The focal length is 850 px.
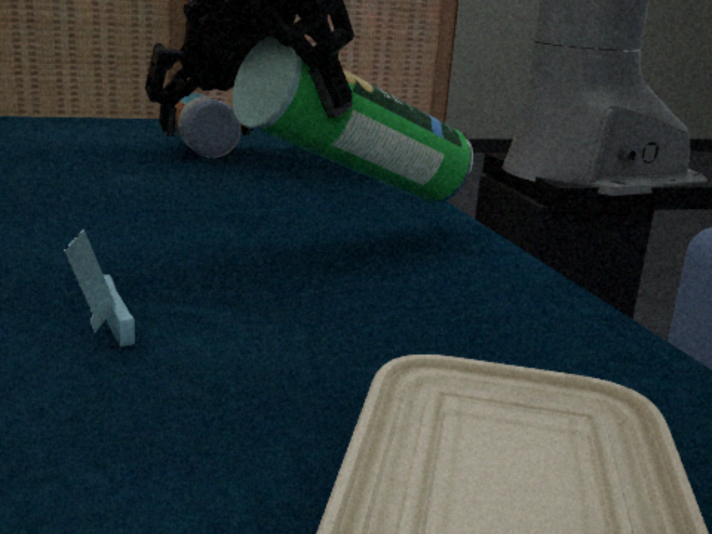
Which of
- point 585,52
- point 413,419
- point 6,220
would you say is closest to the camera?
point 413,419

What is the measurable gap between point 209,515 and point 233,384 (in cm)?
11.5

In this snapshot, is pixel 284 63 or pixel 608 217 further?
pixel 608 217

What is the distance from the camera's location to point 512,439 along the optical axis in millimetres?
334

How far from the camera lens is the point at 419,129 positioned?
66.2 centimetres

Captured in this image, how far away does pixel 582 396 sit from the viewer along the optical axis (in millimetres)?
371

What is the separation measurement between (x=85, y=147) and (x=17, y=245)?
369 mm

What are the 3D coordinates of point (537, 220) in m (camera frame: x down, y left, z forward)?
(-0.048, -0.188, 0.879)

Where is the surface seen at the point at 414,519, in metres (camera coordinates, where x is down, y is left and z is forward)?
(0.083, -0.019, 0.277)

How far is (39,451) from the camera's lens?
375 mm

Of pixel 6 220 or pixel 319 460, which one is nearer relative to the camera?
pixel 319 460

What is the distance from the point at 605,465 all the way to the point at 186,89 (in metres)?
0.719

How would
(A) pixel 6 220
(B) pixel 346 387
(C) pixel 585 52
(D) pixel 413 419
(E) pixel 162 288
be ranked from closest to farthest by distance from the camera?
(D) pixel 413 419 → (B) pixel 346 387 → (E) pixel 162 288 → (A) pixel 6 220 → (C) pixel 585 52

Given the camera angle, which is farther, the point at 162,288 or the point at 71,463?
the point at 162,288

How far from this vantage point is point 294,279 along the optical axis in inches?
24.04

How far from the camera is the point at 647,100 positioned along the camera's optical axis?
0.892 meters

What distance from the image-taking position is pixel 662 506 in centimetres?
29.6

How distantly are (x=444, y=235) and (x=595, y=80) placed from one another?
25.9 cm

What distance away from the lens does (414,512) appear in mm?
281

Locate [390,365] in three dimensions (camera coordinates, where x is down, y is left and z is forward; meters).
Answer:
(0.044, -0.016, 0.379)

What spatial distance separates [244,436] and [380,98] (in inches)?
12.63

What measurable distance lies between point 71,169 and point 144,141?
17.5cm

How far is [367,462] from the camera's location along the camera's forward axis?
1.010 feet
